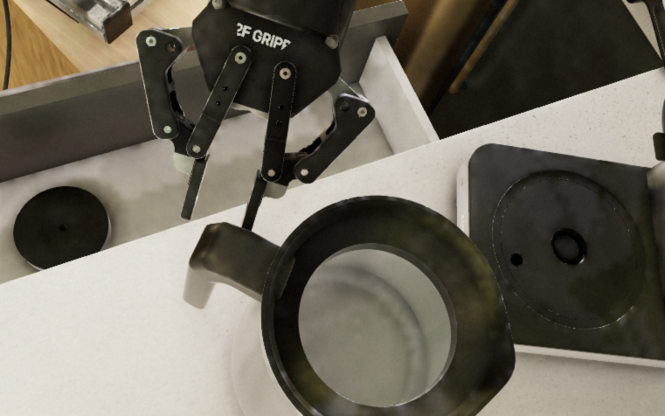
Compute the depth of the steel jug near <327, 311> in camera coordinates. Give it in metres.
approximately 0.480 m
How far off is point <147, 401> from whoever took this picture, in metres?
approximately 0.441 m
Point <280, 225> — depth, in metres?
approximately 0.510 m
I'd like the distance from the camera to point <443, 108>. Give it in metres.
approximately 1.216 m
Determine whether point <404, 48> is positioned at a distance of less than 2 m from the camera.
yes
What is the distance between the camera and point <229, 142>, in metres?
approximately 0.706 m
In this image, is point <28, 331> over 0.9 m away from the camera?
no
What's the distance to point <43, 87> from the camera position, in metres?
approximately 0.558 m
